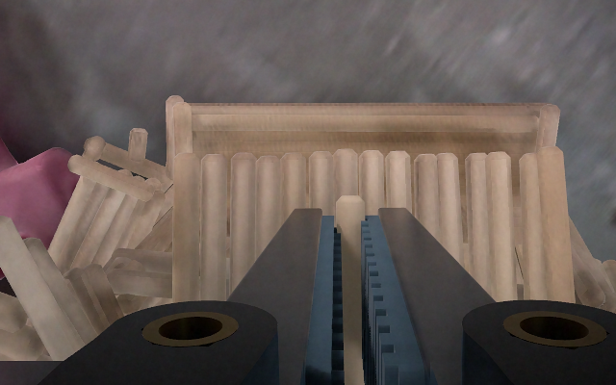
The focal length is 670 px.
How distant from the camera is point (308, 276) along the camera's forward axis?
72mm

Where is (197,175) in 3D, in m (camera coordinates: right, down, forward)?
(-0.019, -0.003, 0.118)

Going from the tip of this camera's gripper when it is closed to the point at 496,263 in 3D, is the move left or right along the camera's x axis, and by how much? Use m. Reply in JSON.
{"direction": "right", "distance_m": 0.025}

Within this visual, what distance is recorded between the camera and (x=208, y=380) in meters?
0.035

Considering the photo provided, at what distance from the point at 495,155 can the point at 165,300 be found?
145 mm

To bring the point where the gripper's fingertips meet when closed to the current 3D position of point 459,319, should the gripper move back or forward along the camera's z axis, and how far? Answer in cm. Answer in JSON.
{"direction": "back", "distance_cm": 5.1}

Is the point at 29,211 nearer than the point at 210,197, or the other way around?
the point at 210,197

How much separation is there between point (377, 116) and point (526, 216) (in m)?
0.065

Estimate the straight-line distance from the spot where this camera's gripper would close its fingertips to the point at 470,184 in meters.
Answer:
0.028

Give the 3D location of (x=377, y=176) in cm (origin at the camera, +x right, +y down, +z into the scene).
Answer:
(1.2, -0.3, 11.7)

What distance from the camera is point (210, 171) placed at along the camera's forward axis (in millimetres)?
116

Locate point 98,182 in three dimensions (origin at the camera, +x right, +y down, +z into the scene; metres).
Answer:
(-0.055, -0.003, 0.175)

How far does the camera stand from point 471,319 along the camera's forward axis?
0.043 m

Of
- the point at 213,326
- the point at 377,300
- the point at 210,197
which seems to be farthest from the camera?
the point at 210,197

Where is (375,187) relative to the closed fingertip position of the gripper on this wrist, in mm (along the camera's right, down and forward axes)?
(5, -16, 8)

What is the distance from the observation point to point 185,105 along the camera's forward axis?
0.169 m

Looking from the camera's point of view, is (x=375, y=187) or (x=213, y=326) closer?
(x=213, y=326)

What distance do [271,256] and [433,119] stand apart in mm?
100

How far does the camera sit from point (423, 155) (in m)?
0.118

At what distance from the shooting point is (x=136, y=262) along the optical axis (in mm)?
131

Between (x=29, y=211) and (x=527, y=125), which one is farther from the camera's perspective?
(x=29, y=211)

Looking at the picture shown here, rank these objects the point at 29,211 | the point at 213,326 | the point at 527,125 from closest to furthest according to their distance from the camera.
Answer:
the point at 213,326 → the point at 527,125 → the point at 29,211

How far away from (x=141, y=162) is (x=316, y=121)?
5.0cm

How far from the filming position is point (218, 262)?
11.6 centimetres

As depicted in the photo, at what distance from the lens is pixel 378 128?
0.171 meters

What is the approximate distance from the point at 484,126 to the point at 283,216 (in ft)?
0.243
